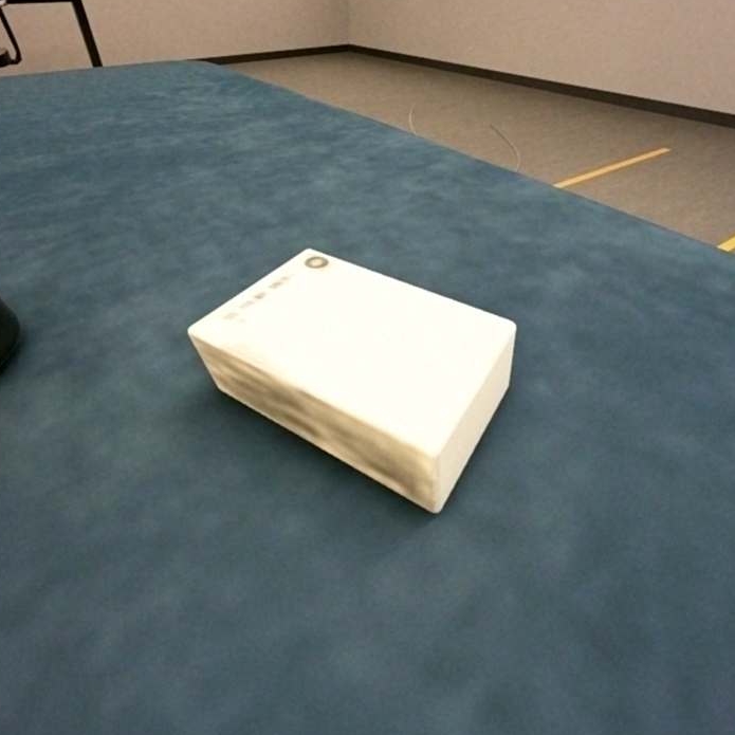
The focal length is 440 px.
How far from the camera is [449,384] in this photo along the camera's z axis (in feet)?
0.324

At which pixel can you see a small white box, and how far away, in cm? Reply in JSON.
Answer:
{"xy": [403, 368], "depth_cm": 10.2}

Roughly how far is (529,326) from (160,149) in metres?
0.280

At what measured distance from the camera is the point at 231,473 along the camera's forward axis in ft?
0.361

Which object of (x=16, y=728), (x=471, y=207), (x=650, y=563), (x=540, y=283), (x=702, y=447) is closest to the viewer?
(x=16, y=728)

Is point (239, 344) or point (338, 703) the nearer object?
point (338, 703)

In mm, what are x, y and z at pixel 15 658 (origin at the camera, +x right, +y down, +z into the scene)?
(-65, 53, 80)

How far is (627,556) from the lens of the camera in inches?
3.82

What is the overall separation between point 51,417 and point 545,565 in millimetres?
132

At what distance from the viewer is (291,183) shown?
25.3 cm

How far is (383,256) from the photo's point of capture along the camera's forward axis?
192 mm

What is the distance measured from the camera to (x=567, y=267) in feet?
0.613

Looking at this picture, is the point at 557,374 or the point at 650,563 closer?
the point at 650,563

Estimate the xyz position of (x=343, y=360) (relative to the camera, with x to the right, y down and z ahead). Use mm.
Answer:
(-6, -2, 104)

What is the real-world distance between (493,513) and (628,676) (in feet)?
0.117

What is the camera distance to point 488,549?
97 millimetres

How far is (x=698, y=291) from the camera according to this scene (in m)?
0.174

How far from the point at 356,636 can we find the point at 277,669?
1.5 cm
